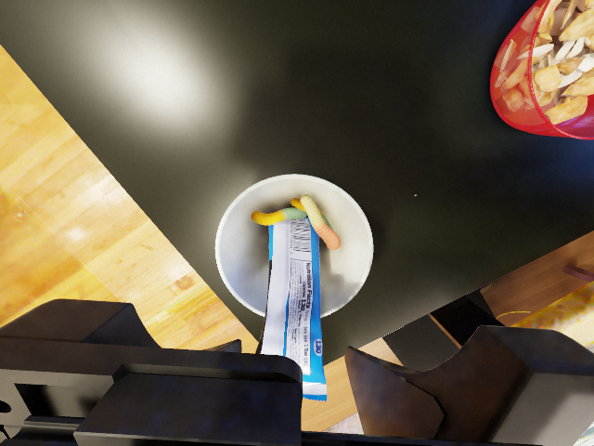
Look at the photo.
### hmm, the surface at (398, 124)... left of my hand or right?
right

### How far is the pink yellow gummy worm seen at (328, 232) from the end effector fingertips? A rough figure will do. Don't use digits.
four inches

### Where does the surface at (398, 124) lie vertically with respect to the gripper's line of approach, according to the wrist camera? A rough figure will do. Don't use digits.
up: six inches

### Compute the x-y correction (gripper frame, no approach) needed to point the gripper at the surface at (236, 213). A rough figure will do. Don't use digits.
left: two inches, up: three inches

